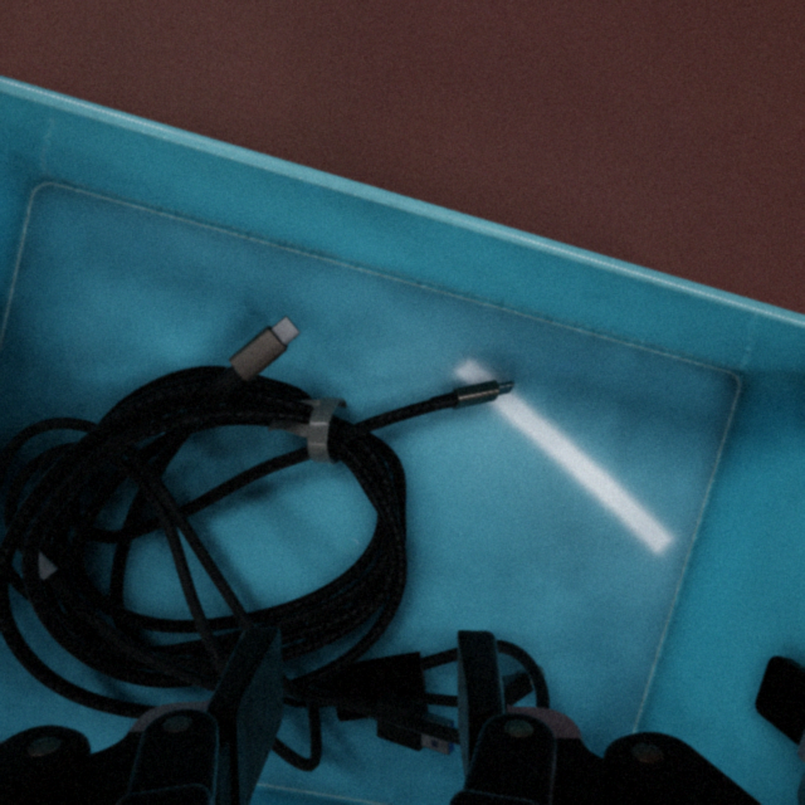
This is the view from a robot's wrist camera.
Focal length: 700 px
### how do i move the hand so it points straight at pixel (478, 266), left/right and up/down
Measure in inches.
Adjust 1.1 in to the right and 3.8 in up.

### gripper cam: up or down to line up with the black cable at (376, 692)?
Shift down, then it points at the black cable at (376, 692).

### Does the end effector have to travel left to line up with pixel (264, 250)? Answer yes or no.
yes

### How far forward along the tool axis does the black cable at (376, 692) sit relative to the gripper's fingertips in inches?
Roughly 4.5 in.

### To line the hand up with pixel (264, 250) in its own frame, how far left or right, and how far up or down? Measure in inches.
To center pixel (264, 250) on the tool axis, the gripper moves 1.9 in to the left and 4.1 in up.

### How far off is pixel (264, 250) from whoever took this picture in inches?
10.6 in.

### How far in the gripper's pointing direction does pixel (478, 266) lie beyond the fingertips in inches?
3.0 in ahead.

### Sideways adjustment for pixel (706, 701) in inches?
Around 4.9 in to the right.

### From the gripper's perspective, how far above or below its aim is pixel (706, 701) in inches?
Target offset 2.8 in down.

